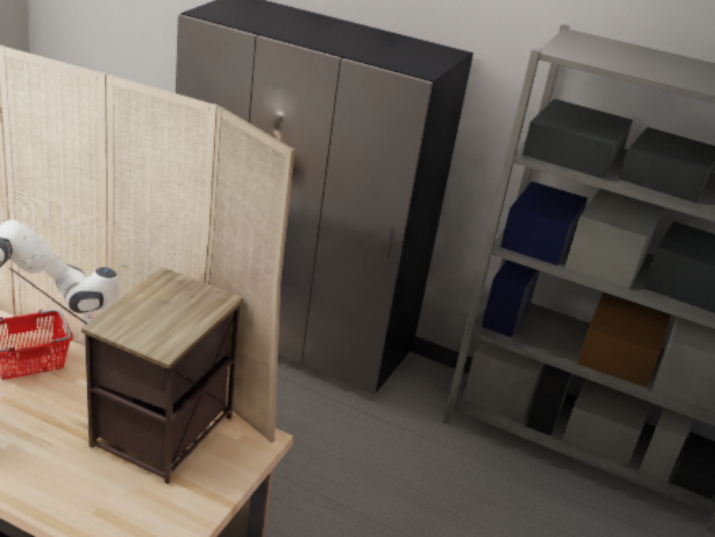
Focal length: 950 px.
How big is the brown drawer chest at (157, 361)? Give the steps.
Physical size: about 63.2 cm
Edge pixels: (147, 471), (167, 268)
Size in the image = sqrt((167 - 147)^2 + (471 - 268)^2) = 204 px
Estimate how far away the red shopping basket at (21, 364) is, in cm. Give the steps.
Physical size: about 21.3 cm
Edge pixels: (24, 314), (36, 373)
Size in the image = sqrt((36 - 24)^2 + (373 - 314)^2) = 60 px
Distance = focal length * physical size / size in the image = 950 * 21.3 / 60 = 337.2 cm
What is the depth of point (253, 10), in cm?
430.2
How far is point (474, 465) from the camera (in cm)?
425.4
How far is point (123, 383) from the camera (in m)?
2.81
